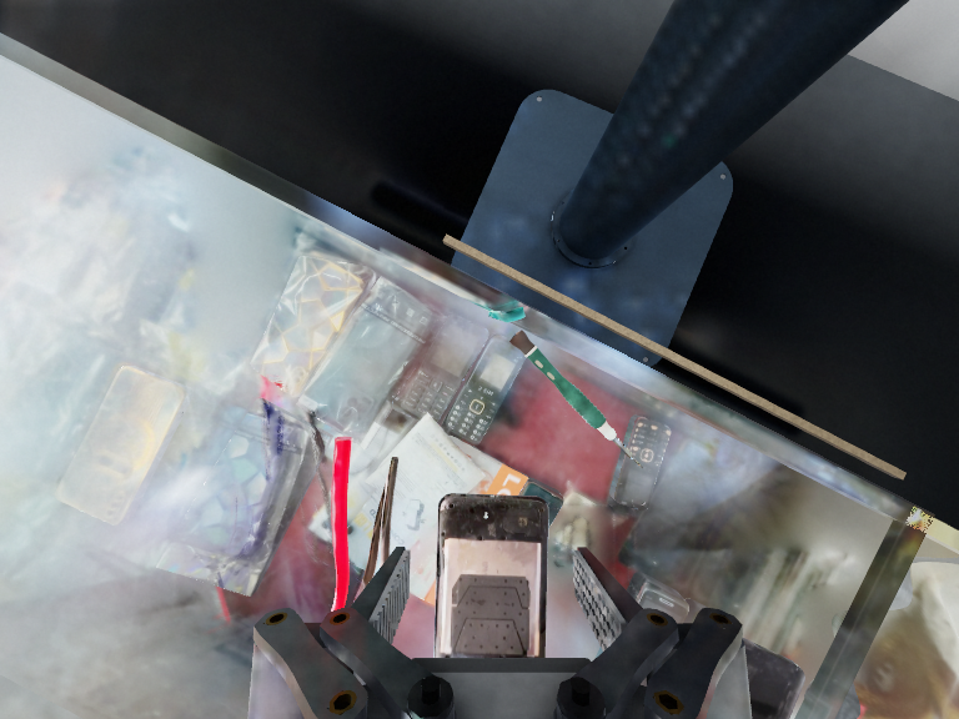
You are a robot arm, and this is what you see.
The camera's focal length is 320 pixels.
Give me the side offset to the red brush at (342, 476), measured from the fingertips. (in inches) Left 3.7 inches.
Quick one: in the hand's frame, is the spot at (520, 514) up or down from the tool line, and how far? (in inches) Up 0.5 inches.
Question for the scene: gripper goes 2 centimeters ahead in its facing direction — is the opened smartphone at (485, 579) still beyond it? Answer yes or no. Yes.
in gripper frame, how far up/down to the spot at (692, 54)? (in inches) Up 15.5 inches.
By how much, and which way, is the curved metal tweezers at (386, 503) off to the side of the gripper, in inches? Left 2.6 inches.
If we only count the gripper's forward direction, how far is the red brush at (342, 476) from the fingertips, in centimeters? ~2.8 centimeters.
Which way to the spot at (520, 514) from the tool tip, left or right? Right.
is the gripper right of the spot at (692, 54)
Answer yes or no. No.
